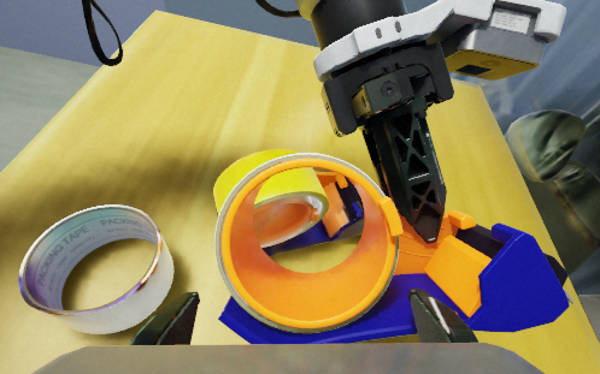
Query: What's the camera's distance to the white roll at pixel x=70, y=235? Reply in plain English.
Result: It's about 24.4 centimetres away.
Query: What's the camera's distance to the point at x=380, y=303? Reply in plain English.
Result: It's about 15.2 centimetres away.
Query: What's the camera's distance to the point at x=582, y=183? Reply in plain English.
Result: It's about 56.5 centimetres away.
